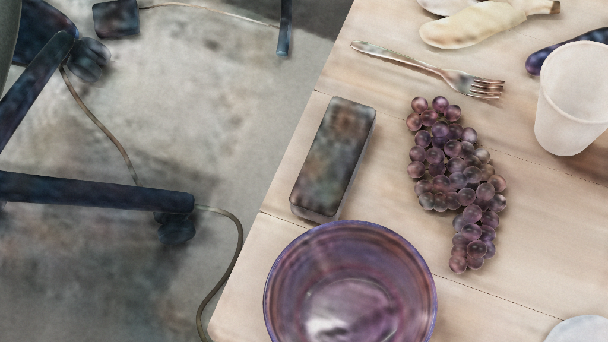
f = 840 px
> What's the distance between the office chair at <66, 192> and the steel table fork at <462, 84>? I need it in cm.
62.1
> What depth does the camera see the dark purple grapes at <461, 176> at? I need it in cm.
84.6
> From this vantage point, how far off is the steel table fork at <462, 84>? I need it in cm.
92.0
